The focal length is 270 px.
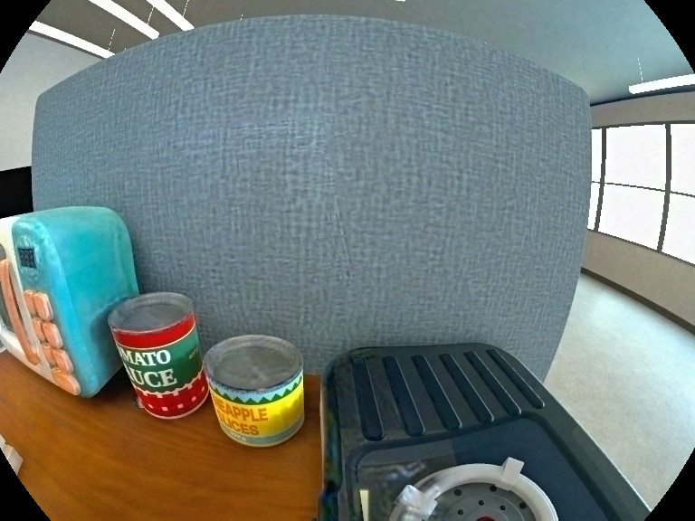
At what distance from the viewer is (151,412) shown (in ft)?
0.48

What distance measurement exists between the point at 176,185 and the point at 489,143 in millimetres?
256

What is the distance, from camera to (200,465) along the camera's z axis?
0.401ft

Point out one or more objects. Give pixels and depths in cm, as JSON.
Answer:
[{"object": "tomato sauce can", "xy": [168, 377], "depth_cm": 14.7}, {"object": "yellow pineapple can", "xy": [250, 412], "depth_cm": 13.5}]

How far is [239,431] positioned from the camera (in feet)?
0.46

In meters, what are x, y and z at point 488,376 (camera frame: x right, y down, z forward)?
(0.106, 0.088, 0.173)

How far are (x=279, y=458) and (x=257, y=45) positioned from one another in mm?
301

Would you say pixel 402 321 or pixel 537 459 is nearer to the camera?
pixel 537 459

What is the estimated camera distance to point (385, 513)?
0.268 feet

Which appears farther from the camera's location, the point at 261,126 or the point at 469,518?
the point at 261,126

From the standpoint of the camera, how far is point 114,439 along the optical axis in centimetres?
11.3

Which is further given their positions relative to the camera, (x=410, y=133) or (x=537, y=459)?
(x=410, y=133)

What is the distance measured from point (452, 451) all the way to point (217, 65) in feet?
1.02

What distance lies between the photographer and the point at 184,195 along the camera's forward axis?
19.0 cm

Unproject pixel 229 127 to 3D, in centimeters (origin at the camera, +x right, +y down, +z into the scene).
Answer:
(-9.0, -10.1, 17.7)

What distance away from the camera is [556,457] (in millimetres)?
95

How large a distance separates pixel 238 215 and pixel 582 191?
1.047 feet

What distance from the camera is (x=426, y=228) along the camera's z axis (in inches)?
7.96
